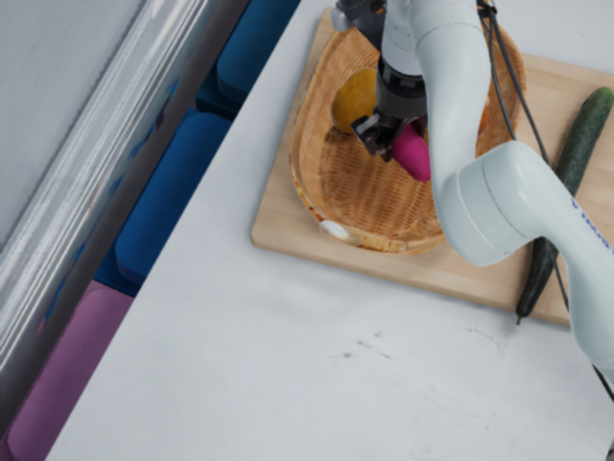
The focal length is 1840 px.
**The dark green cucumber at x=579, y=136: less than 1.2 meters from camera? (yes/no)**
no

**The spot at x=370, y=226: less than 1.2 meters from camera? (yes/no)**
no

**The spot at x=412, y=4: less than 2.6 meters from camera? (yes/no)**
yes

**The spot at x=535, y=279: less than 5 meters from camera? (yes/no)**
yes

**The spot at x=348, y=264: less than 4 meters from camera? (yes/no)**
yes

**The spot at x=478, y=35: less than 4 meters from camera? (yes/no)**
yes

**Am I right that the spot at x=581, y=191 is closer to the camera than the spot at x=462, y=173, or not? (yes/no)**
no

